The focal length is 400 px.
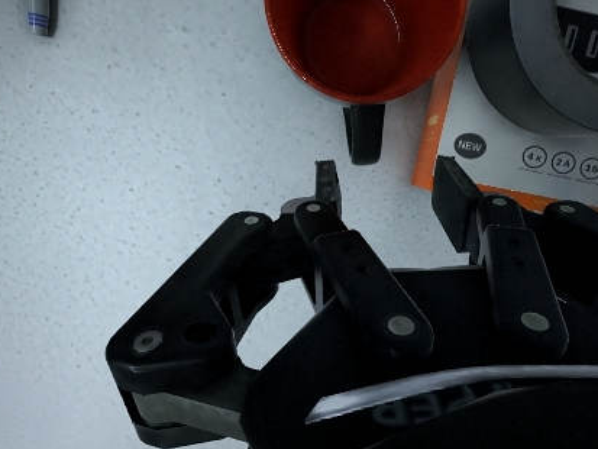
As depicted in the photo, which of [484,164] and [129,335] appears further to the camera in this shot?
[484,164]

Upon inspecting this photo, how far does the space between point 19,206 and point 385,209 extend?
9.51 inches

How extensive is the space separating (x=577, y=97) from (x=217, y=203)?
21.2cm

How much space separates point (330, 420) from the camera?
66mm

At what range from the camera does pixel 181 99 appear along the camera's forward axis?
10.40 inches

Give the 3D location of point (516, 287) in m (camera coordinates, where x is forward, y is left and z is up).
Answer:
(0.080, -0.045, -0.013)

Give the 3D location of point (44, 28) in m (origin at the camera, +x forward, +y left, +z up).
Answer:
(0.254, 0.151, 0.118)

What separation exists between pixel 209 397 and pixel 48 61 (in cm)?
26.7

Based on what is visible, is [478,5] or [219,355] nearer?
[219,355]

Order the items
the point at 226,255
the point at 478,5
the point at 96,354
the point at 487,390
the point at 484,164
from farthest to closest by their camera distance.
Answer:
the point at 96,354, the point at 484,164, the point at 478,5, the point at 226,255, the point at 487,390

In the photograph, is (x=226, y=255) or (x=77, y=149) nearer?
(x=226, y=255)

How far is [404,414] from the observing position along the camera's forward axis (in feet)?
0.214

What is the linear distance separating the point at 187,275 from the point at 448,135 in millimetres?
175

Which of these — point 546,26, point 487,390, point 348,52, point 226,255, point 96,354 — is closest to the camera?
point 487,390

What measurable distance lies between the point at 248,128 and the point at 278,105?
25 mm

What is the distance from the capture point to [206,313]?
86 mm

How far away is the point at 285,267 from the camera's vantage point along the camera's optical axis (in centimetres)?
12.4

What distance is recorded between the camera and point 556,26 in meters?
0.159

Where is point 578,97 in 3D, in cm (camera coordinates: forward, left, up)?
(16.4, -12.2, 5.5)

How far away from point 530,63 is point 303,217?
0.127 metres

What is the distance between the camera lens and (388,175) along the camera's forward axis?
10.50 inches

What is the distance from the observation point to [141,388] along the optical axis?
79mm

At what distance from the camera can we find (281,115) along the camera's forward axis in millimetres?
263
